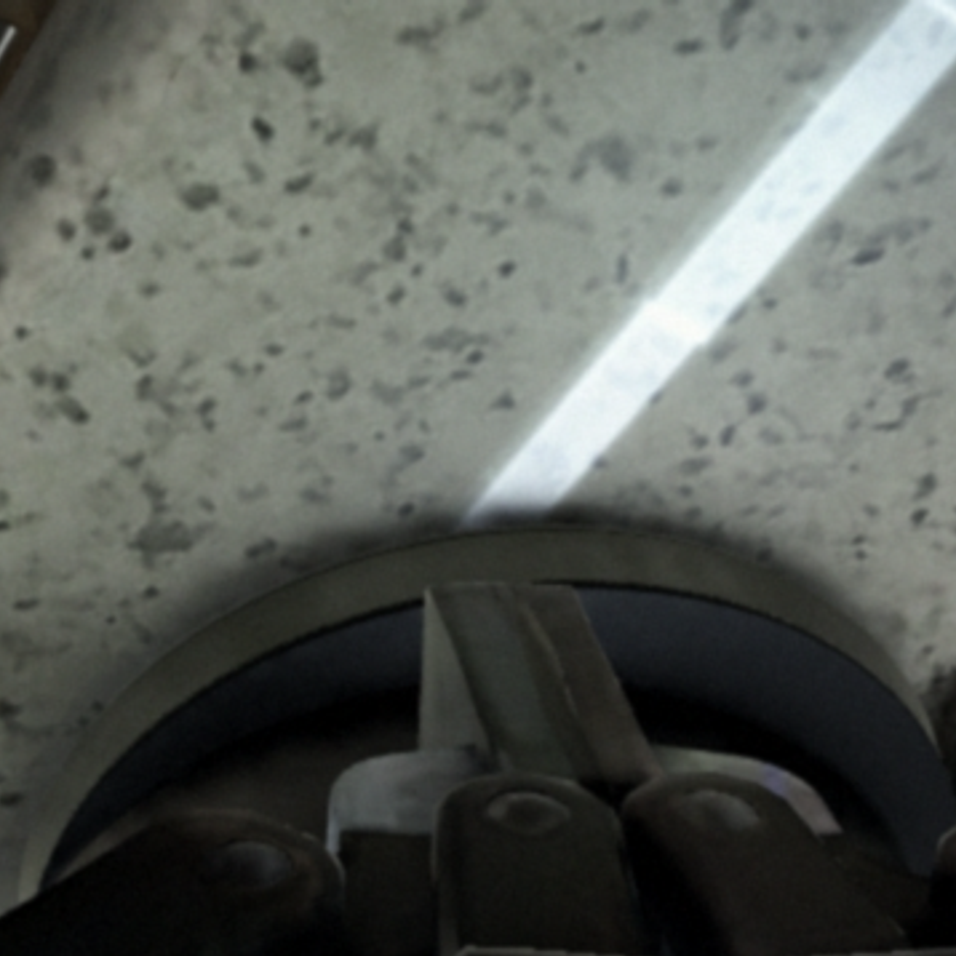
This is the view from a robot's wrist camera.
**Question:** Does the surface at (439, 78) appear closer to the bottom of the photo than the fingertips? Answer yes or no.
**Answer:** No.

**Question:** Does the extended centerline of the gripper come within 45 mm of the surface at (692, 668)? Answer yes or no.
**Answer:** no

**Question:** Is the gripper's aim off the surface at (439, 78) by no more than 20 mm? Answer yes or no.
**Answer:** no

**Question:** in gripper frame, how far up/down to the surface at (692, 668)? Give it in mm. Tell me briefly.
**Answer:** Move 48 mm down.

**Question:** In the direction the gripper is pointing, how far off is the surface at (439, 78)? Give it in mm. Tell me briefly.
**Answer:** Roughly 88 mm.

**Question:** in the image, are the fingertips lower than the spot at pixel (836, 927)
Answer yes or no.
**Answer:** No.

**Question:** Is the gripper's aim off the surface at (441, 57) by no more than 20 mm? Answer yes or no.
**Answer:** no

